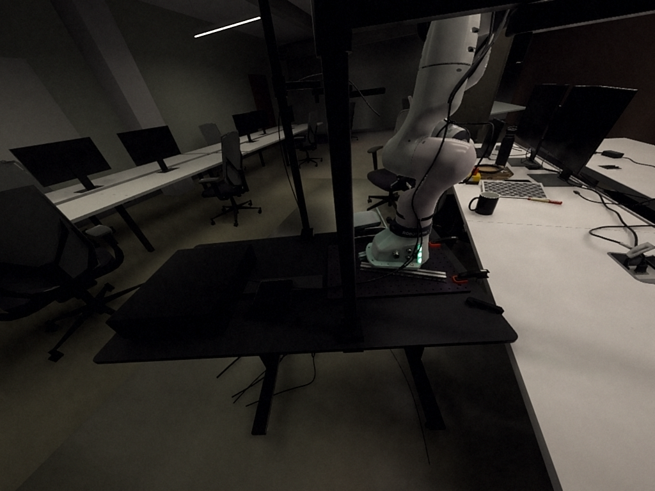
[INFO] the black cup at (486, 204) camera range (centimetres): 103.2
[INFO] distance pixel (536, 365) to the checkered calibration board at (519, 191) (centimetres): 111.7
[INFO] lens-to-checkered calibration board at (519, 191) distance (centimetres): 120.8
